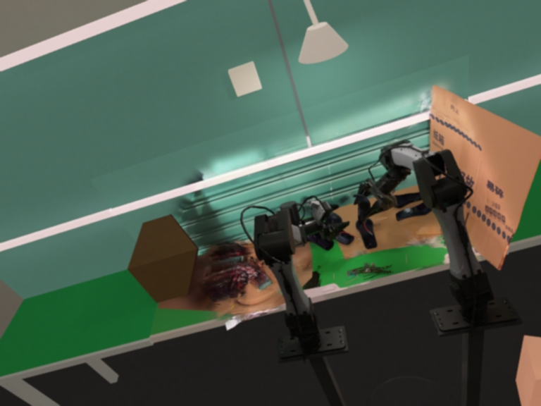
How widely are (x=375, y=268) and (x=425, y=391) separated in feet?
1.401

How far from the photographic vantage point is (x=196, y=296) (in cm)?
138.8

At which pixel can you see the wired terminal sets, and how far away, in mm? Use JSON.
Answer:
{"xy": [351, 274], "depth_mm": 1236}

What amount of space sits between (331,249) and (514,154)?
0.663m

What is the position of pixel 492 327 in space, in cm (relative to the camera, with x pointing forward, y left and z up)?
(97.3, -59.1, -33.2)

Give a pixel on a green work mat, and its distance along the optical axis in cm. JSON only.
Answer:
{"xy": [327, 259], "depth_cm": 133.0}

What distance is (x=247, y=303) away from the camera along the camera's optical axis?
4.219 feet

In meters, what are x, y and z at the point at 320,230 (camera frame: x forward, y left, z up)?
(1.223, -0.169, -0.091)

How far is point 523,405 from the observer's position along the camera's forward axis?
4.617 feet

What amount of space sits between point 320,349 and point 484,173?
2.300 feet

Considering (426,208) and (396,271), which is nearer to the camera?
(396,271)

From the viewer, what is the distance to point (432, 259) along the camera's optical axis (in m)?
1.191

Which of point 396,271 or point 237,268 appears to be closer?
point 396,271

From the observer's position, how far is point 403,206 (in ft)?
4.605

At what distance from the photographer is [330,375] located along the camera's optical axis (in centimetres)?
116.4

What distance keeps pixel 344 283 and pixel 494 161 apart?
0.577 metres

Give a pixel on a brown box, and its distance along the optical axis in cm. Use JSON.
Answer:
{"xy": [158, 259], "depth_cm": 128.4}

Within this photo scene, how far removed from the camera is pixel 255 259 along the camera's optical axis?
1443 mm

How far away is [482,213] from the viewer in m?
1.115
